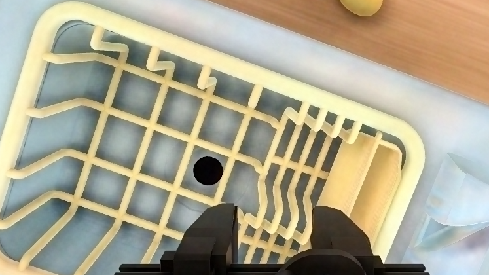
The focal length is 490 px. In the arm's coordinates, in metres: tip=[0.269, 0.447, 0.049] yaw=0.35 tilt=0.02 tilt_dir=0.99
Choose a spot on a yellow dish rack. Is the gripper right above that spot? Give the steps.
Yellow dish rack: pixel (371, 165)
Spot straight below the gripper: (274, 185)
Offset right in the picture ≈ 0.051 m
Offset up in the picture ≈ 0.013 m
Picture right, in the arm's axes = (cos(yaw), sin(yaw)) = (cos(0.35), sin(0.35)) = (0.939, 0.343)
Picture up, in the arm's axes = (-sin(yaw), cos(yaw)) = (-0.343, 0.939)
Move = offset right * picture right + offset up * picture up = 0.051 * (0.939, 0.343) + 0.013 * (-0.343, 0.939) = (0.043, 0.030) m
Goal = tip + move = (0.269, 0.447) + (0.043, 0.030) = (0.312, 0.477) m
Length of the move = sqrt(0.043^2 + 0.030^2) = 0.052 m
Lined up (within 0.02 m)? 0.052 >= 0.02, so no
